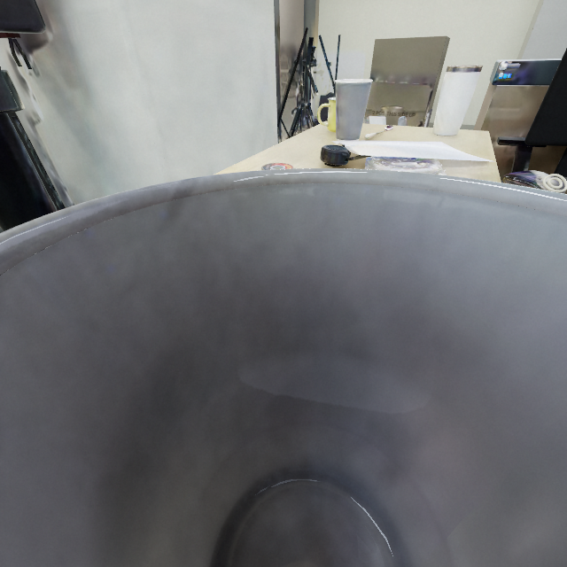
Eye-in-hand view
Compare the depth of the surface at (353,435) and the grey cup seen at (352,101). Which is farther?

The grey cup seen at (352,101) is further away.

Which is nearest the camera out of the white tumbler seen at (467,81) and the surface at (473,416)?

The surface at (473,416), by the look of it.

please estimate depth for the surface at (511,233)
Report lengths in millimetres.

Close to 52 millimetres.

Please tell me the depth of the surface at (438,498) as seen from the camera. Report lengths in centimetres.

7.9 centimetres, roughly.

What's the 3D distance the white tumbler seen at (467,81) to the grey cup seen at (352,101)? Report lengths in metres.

That's roughly 0.310 metres.

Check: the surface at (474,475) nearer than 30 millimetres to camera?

nope

